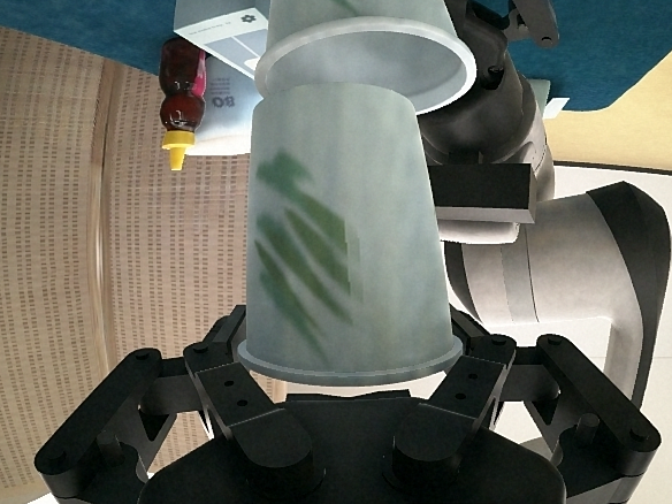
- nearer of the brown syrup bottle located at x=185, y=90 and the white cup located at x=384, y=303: the white cup
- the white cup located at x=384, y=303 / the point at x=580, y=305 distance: 20 centimetres
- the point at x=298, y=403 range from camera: 8 centimetres
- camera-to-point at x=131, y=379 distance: 9 centimetres
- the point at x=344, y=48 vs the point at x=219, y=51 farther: the point at x=219, y=51
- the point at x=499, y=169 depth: 18 centimetres
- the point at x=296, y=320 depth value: 9 centimetres
